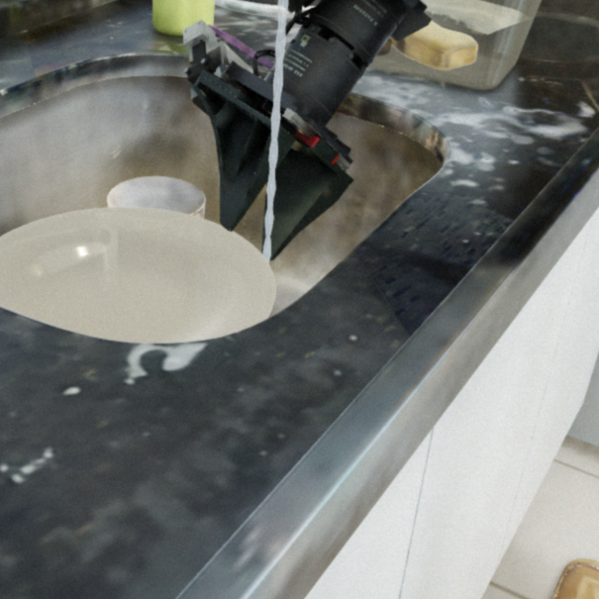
3D distance between the spot at pixel (56, 109) and the spot at pixel (195, 25) (m)	0.139
distance camera to the spot at pixel (405, 202) (m)	0.619
the spot at pixel (388, 254) compared to the spot at pixel (164, 128), nearer	spot at pixel (388, 254)
lens-to-spot at pixel (195, 25) distance (m)	0.768
line length the spot at pixel (388, 254) to the spot at pixel (405, 202) (m)	0.072
